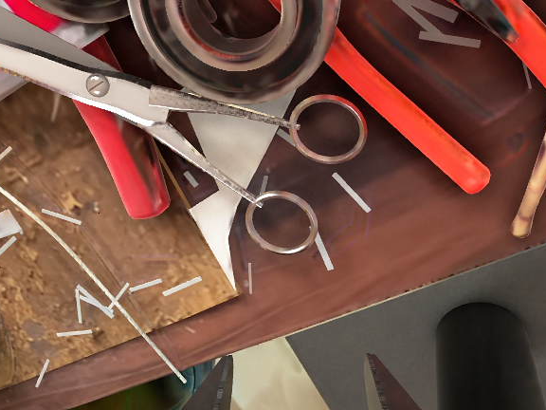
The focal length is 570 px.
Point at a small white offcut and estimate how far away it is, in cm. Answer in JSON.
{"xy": [5, 221], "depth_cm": 25.1}
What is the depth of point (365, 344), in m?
0.885
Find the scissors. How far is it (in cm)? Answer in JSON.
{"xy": [34, 61], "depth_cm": 19.5}
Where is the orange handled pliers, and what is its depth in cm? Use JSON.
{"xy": [459, 163], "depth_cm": 18.8}
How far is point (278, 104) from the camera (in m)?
0.207
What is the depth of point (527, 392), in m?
0.656
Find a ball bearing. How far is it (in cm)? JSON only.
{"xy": [254, 71], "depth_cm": 17.8}
